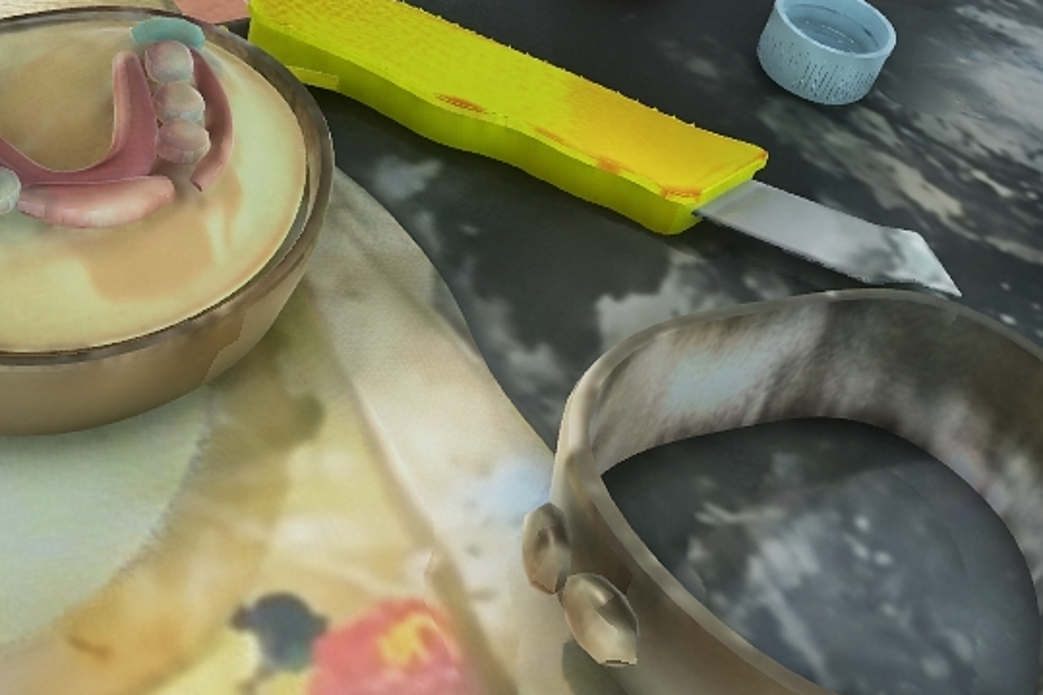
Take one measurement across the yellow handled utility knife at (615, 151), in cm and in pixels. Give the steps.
Physical size ≈ 16.9 cm
Edge pixels: (249, 1), (961, 294)
Size in the image = sqrt((961 - 249)^2 + (294 - 1)^2) = 770 px
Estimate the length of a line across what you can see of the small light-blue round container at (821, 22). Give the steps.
Physical size ≈ 3.0 cm
Edge pixels: (770, 17), (878, 71)
Size in the image = sqrt((878 - 770)^2 + (71 - 17)^2) = 121 px
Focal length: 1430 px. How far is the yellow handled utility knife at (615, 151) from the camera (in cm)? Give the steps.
Distance = focal length * physical size / size in the image = 1430 * 16.9 / 770 = 31.4 cm
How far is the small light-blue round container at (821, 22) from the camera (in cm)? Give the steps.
Distance = focal length * physical size / size in the image = 1430 * 3.0 / 121 = 35.5 cm
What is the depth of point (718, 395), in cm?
26.4
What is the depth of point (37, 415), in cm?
23.1
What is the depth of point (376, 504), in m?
0.242
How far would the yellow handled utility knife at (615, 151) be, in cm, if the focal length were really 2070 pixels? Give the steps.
Distance = focal length * physical size / size in the image = 2070 * 16.9 / 770 = 45.4 cm
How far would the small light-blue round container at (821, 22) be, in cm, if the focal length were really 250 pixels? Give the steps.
Distance = focal length * physical size / size in the image = 250 * 3.0 / 121 = 6.2 cm
